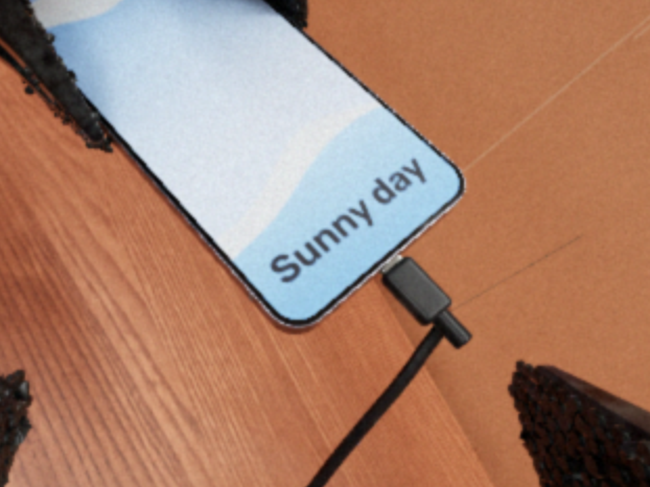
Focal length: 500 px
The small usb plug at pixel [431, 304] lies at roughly 14.1 centimeters from the camera.
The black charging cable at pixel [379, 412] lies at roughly 14.3 centimeters from the camera.
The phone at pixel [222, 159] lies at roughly 14.9 centimeters from the camera.
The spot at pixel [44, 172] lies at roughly 38.4 centimeters from the camera.
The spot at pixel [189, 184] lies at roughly 14.4 centimeters from the camera.
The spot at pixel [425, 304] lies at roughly 14.0 centimeters from the camera.
